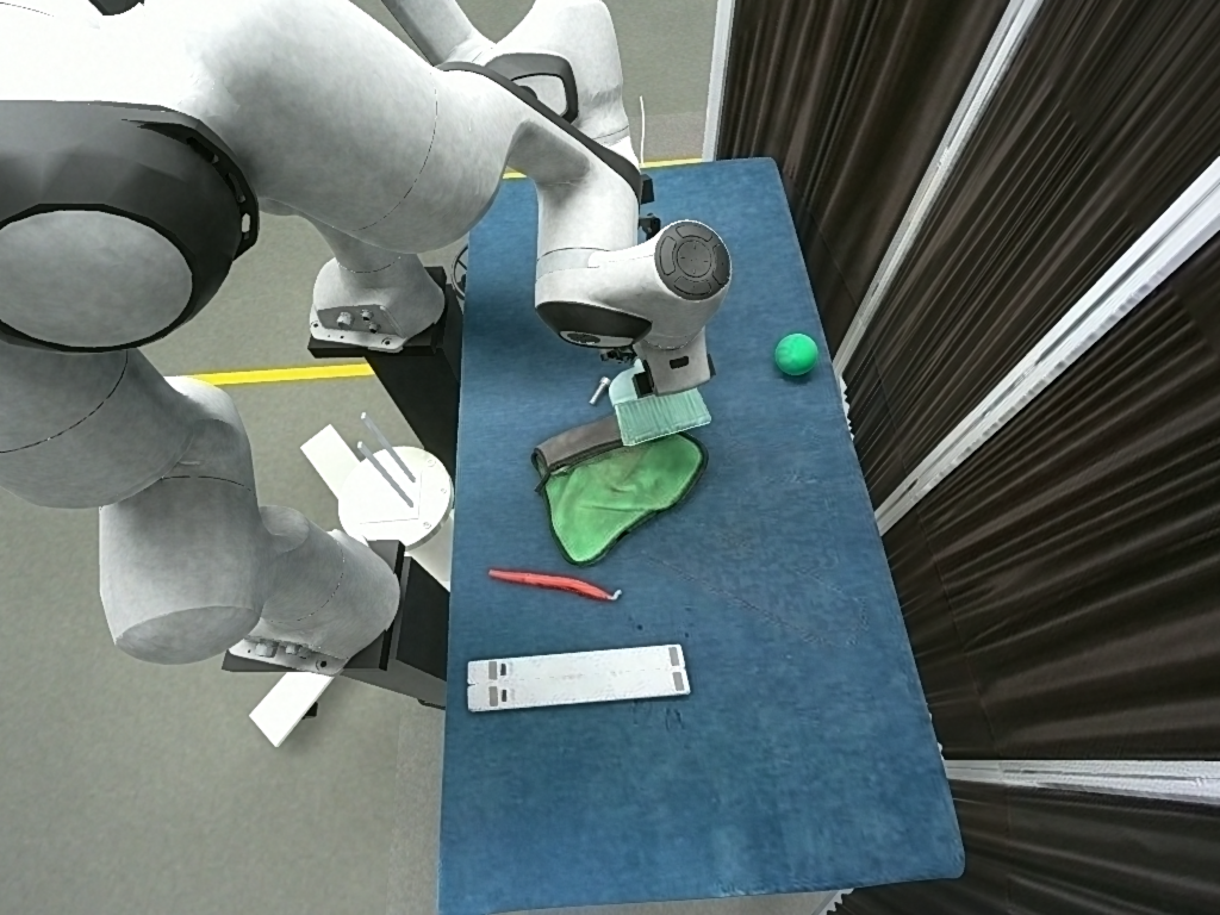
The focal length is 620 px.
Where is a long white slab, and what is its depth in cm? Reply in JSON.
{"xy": [551, 684], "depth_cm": 77.3}
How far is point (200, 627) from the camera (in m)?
0.454
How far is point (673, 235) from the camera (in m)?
0.521
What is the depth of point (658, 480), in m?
0.888
